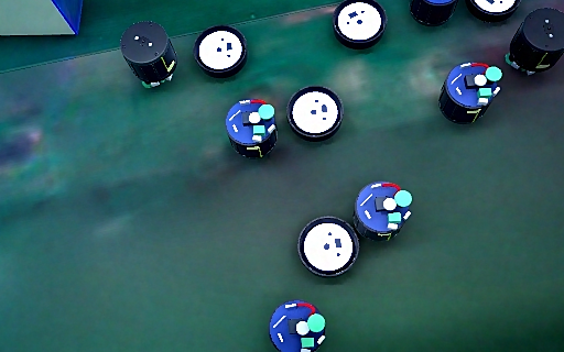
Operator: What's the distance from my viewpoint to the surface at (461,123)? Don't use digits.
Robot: seventy-one centimetres
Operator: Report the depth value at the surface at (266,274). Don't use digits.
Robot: sixty-seven centimetres
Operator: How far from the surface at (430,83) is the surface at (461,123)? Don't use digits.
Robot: six centimetres
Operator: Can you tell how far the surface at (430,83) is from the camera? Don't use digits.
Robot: seventy-three centimetres
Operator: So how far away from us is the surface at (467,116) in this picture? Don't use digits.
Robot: sixty-nine centimetres
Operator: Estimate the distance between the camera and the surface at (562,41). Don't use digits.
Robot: sixty-six centimetres
